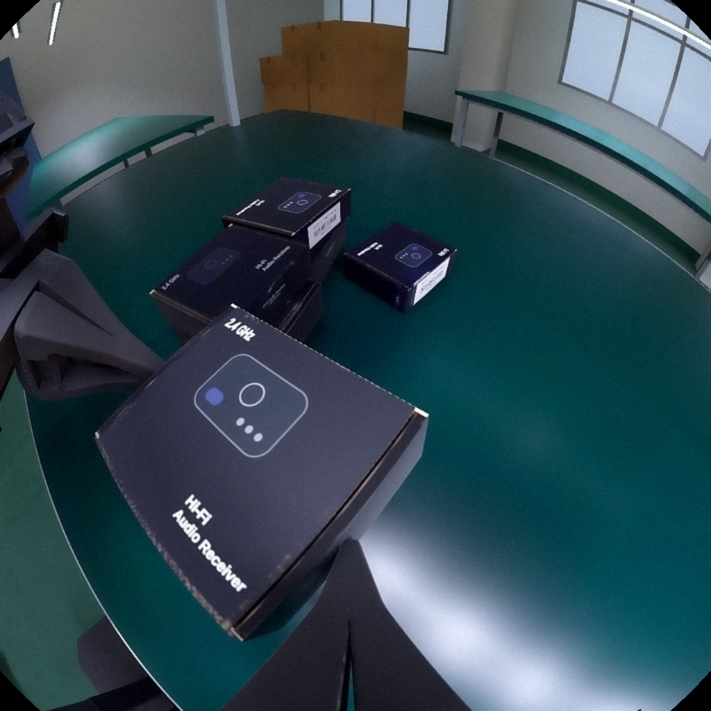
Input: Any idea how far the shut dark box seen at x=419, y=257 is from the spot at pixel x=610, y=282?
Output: 351 mm
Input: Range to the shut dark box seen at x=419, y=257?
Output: 363 mm
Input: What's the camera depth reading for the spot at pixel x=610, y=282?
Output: 416 mm
